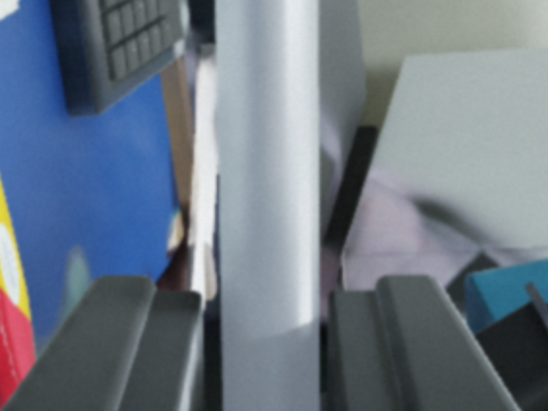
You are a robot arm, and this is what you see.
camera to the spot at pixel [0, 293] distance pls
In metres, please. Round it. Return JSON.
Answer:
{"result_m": 0.49}
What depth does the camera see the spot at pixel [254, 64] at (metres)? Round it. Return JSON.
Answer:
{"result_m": 0.08}
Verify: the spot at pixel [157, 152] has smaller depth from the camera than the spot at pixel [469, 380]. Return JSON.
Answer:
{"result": false}
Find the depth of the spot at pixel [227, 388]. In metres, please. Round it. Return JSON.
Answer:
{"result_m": 0.08}
